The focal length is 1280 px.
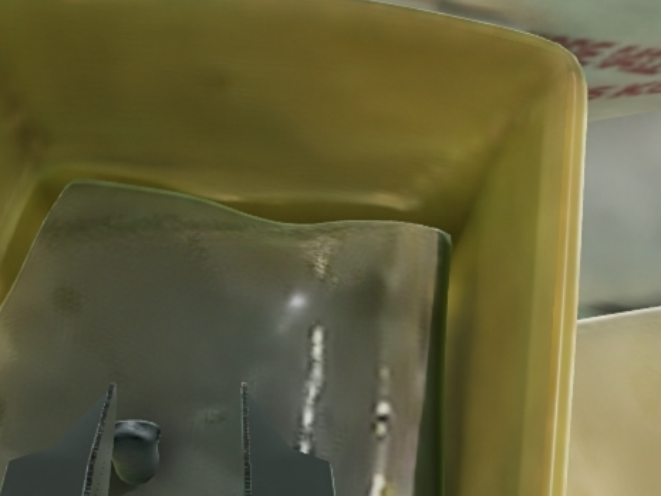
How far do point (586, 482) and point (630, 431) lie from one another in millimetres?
21

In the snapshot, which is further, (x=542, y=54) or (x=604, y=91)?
(x=604, y=91)

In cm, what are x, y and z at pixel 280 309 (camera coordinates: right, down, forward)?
(-1.2, 1.4, 29.9)

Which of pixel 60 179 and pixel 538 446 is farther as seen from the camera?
pixel 60 179

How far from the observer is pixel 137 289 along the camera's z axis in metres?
0.313

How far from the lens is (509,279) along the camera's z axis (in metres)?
0.290

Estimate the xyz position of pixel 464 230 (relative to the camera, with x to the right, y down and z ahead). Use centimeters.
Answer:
(3.6, -0.5, 35.1)

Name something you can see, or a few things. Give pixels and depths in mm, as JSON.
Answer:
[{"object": "small dark cylinder", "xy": [128, 451], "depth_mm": 281}]

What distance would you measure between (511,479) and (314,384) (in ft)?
0.188

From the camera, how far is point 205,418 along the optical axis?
0.294m

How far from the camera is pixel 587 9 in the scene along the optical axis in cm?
29.9

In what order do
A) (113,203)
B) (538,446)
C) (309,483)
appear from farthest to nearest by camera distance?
1. (113,203)
2. (538,446)
3. (309,483)

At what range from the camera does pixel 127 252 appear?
0.322 metres

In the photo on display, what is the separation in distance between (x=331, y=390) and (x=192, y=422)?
34mm

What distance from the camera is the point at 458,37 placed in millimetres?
294

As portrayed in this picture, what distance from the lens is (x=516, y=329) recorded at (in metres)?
0.277

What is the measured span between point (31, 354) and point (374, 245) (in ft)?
0.294

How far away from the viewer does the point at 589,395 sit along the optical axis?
35.9 centimetres
